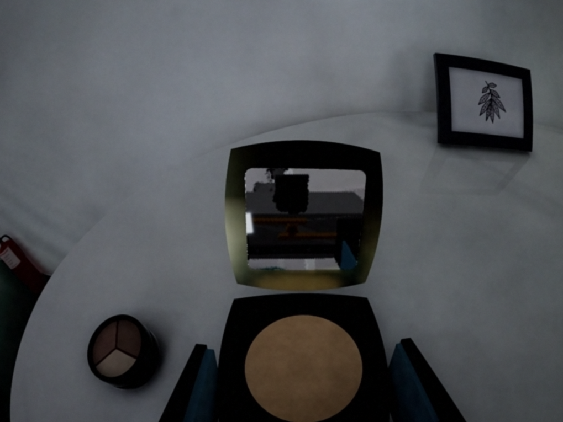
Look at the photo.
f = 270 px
> What is the distance between the camera and the red fire extinguisher at (x=36, y=284)? No need to be exact.
about 110 centimeters
> Looking at this photo, what's the depth of the spot at pixel (x=502, y=141)? No need to be exact.
about 26 centimeters
> between the black square powder compact at (x=295, y=208) and the spot at pixel (x=532, y=202) which is further from camera
the spot at pixel (x=532, y=202)
> Let me check the distance from the spot at pixel (x=97, y=224) to the round makeup pot at (x=116, y=352). No need to be exact.
about 20 centimeters
> Which one is closer up, the spot at pixel (x=251, y=146) or the round makeup pot at (x=116, y=352)?
the spot at pixel (x=251, y=146)
